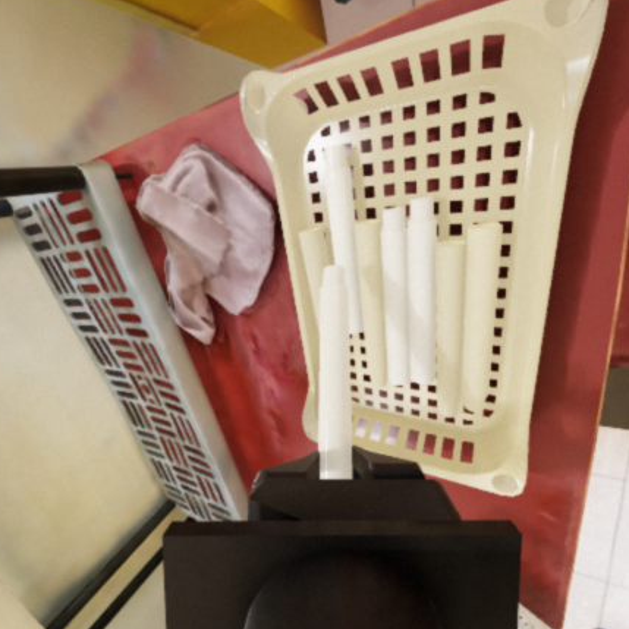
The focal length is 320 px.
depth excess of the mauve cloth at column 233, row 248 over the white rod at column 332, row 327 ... 12.3cm
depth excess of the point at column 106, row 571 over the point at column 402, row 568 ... 43.0cm
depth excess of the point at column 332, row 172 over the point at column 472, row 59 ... 5.9cm
